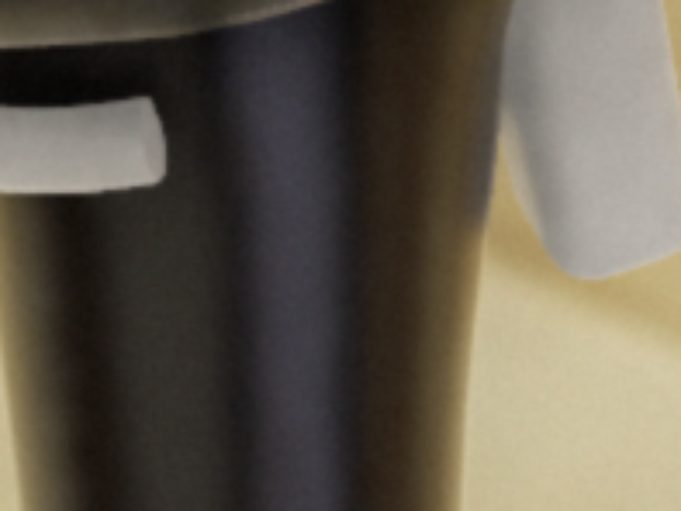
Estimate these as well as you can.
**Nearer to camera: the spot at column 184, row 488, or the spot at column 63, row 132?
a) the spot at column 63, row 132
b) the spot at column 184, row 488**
a) the spot at column 63, row 132

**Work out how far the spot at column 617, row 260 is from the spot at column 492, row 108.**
1.5 centimeters.

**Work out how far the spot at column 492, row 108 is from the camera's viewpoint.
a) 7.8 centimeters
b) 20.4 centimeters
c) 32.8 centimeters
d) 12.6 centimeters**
d) 12.6 centimeters

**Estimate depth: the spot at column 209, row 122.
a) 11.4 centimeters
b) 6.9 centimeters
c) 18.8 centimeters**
a) 11.4 centimeters

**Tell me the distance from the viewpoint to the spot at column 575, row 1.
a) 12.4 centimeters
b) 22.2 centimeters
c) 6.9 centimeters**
a) 12.4 centimeters

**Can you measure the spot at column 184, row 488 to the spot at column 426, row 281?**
2.0 centimeters.

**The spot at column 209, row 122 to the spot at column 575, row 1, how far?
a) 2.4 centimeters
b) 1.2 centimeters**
a) 2.4 centimeters

